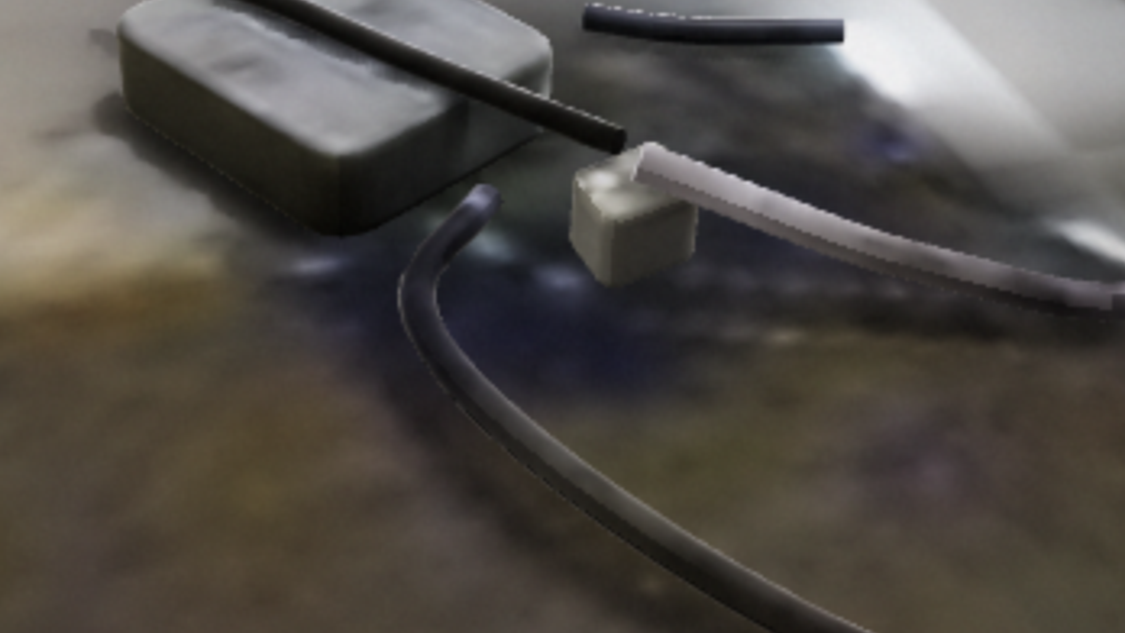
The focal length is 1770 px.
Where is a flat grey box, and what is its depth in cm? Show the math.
Pixel: (299, 62)
Opposite edges: (123, 100), (548, 80)
Size in the image = √((548 - 123)² + (100 - 80)²) = 425 px
Real size ≈ 10.3 cm
Depth = focal length × real size / size in the image = 1770 × 10.3 / 425 = 42.9 cm
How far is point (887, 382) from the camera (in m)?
0.38
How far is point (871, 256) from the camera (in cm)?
38.9
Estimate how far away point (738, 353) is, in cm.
38.1
